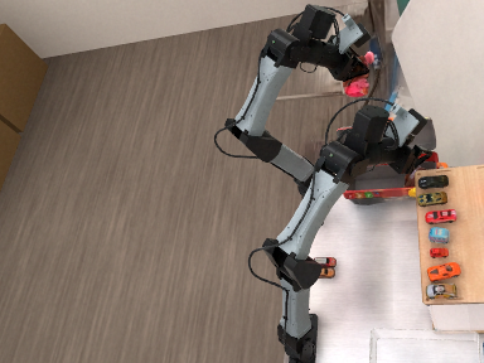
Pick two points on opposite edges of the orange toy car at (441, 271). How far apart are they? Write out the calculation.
True span: about 6.8 cm
Edge pixels: (428, 275), (459, 267)
Span in the image = sqrt((459 - 428)^2 + (275 - 267)^2) = 32 px
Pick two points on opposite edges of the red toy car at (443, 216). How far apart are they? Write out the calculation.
True span: about 6.8 cm
Edge pixels: (424, 218), (455, 215)
Span in the image = sqrt((455 - 424)^2 + (218 - 215)^2) = 31 px
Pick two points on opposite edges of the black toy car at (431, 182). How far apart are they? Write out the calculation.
True span: about 6.8 cm
Edge pixels: (418, 182), (448, 182)
Span in the image = 448 - 418 = 30 px
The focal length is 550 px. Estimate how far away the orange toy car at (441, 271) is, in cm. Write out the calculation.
Depth = focal length * true span / span in the image = 550 * 6.8 / 32 = 116.9 cm
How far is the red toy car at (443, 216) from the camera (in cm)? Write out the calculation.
Depth = focal length * true span / span in the image = 550 * 6.8 / 31 = 120.6 cm
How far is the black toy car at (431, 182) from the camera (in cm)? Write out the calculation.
Depth = focal length * true span / span in the image = 550 * 6.8 / 30 = 124.7 cm
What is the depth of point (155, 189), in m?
2.80
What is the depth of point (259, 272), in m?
2.39
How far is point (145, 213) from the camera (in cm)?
274.0
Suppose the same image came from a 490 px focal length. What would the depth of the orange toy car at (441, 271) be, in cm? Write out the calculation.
Depth = focal length * true span / span in the image = 490 * 6.8 / 32 = 104.1 cm
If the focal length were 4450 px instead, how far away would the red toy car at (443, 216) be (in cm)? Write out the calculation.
Depth = focal length * true span / span in the image = 4450 * 6.8 / 31 = 976.1 cm
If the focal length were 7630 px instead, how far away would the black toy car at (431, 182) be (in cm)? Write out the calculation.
Depth = focal length * true span / span in the image = 7630 * 6.8 / 30 = 1729.5 cm
